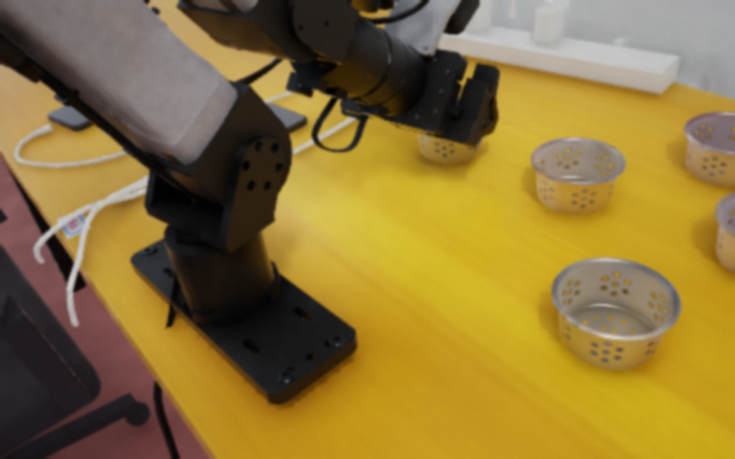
Query: At what distance from the camera does the power strip at x=597, y=60 appear? Roughly is fine.
Result: around 70 cm
Query: Depth check: which is nearer the camera, the white charging cable at x=118, y=194 or the spot at x=10, y=420?
Result: the white charging cable at x=118, y=194
Query: Which one's nearer, the spot at x=213, y=294 or the spot at x=22, y=27?
Result: the spot at x=22, y=27
Query: Nearer to camera: the spot at x=306, y=367, or the spot at x=94, y=109?
Result: the spot at x=94, y=109
Query: Pick the farther one: the spot at x=10, y=333 or the spot at x=128, y=22.
Result: the spot at x=10, y=333
Query: The white charging cable at x=118, y=194 from the power strip at x=597, y=60, distance? Roughly is fine.
Result: around 52 cm
